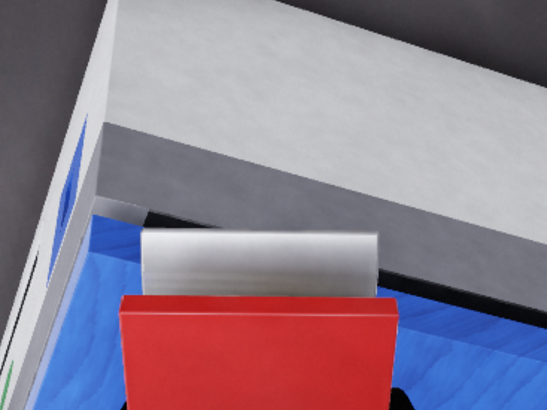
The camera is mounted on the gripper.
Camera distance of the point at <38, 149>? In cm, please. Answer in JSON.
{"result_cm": 28}
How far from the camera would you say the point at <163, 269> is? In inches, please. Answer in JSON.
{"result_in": 5}
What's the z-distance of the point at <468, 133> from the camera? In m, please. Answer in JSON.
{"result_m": 0.24}
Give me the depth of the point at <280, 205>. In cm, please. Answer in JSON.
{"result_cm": 19}
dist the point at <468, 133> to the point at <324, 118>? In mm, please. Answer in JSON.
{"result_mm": 38}
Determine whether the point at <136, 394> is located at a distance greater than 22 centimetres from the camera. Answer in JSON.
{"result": false}
